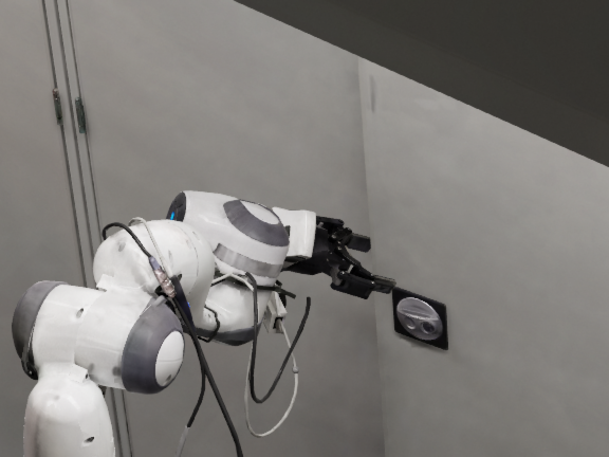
| point (405, 127) depth | 13.8 ft |
| measured depth of point (216, 136) | 15.2 ft |
| point (262, 251) camera range | 13.4 ft |
| line length point (262, 251) to point (598, 391) | 1.8 ft |
| point (577, 327) range from camera | 13.9 ft |
